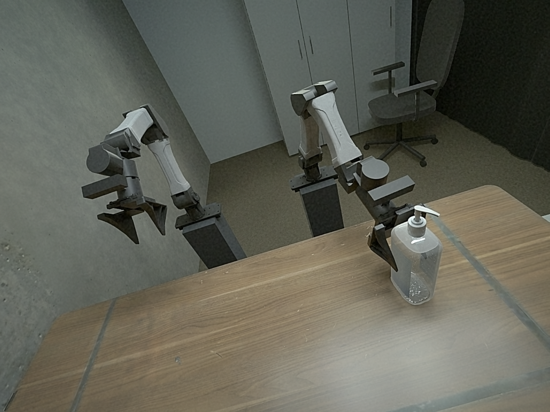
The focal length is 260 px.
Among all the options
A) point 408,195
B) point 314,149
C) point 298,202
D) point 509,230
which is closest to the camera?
point 509,230

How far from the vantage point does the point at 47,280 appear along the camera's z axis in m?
0.92

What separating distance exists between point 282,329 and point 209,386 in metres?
0.20

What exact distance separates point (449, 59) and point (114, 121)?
2.23 metres

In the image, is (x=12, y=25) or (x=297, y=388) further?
(x=12, y=25)

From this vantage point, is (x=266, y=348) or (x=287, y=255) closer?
(x=266, y=348)

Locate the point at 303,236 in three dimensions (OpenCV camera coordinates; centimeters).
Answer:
(22.1, 23.5, 204.0)

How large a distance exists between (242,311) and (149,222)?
1165mm

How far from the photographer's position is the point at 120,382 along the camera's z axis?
662 millimetres

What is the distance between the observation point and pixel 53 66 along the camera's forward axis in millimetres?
1277

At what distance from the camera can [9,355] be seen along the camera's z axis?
745 millimetres

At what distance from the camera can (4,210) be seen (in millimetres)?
856

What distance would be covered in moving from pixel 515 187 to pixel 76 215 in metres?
2.60

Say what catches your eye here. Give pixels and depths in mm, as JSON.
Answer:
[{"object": "large plastic dispenser", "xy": [424, 270], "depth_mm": 509}]

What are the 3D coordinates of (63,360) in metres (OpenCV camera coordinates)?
(-0.611, 0.447, 0.760)

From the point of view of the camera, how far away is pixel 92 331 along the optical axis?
811 mm

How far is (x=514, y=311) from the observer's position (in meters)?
0.54

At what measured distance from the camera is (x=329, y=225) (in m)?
1.15
